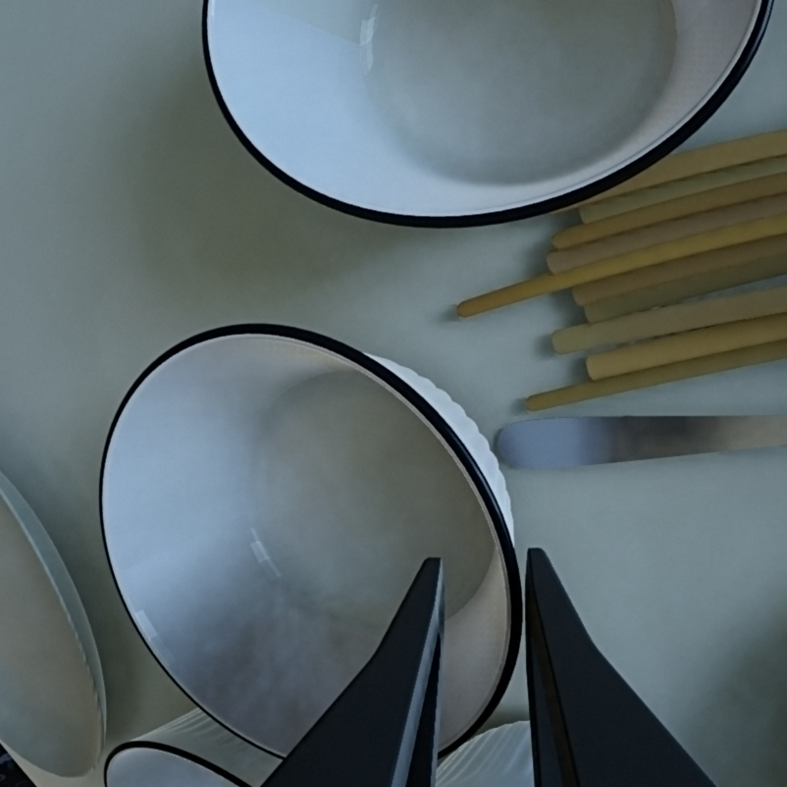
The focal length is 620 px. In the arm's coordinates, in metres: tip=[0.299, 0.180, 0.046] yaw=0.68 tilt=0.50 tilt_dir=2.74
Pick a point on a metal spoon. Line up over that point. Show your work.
Metal spoon: at (574, 445)
Going straight down, the gripper lands at: (500, 544)
Gap right in the image ≈ 0.013 m
Gap up in the image ≈ 0.016 m
Image right, in the arm's axes = (cos(yaw), sin(yaw)) = (cos(0.68), sin(0.68)) = (0.778, 0.629)
Image up, in the arm's axes = (-sin(yaw), cos(yaw)) = (-0.629, 0.778)
Move = gap right × image right + gap up × image up = 0.013 × (0.778, 0.629) + 0.016 × (-0.629, 0.778) = (0.000, 0.021) m
Target = tip + move = (0.299, 0.180) + (0.000, 0.021) = (0.299, 0.201) m
Length of the move = √(0.000² + 0.021²) = 0.021 m
Already lined up (within 0.02 m)? 0.021 ≥ 0.02, so no
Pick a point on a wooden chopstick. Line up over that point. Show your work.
Wooden chopstick: at (723, 358)
Going straight down, the gripper lands at: (500, 544)
Gap right in the image ≈ 0.050 m
Gap up in the image ≈ 0.042 m
Image right, in the arm's axes = (cos(yaw), sin(yaw)) = (cos(0.68), sin(0.68)) = (0.778, 0.629)
Image up, in the arm's axes = (-sin(yaw), cos(yaw)) = (-0.629, 0.778)
Move = gap right × image right + gap up × image up = 0.050 × (0.778, 0.629) + 0.042 × (-0.629, 0.778) = (0.012, 0.064) m
Target = tip + move = (0.299, 0.180) + (0.012, 0.064) = (0.311, 0.244) m
Length of the move = √(0.012² + 0.064²) = 0.065 m
Already lined up (within 0.02 m)? 0.065 ≥ 0.02, so no
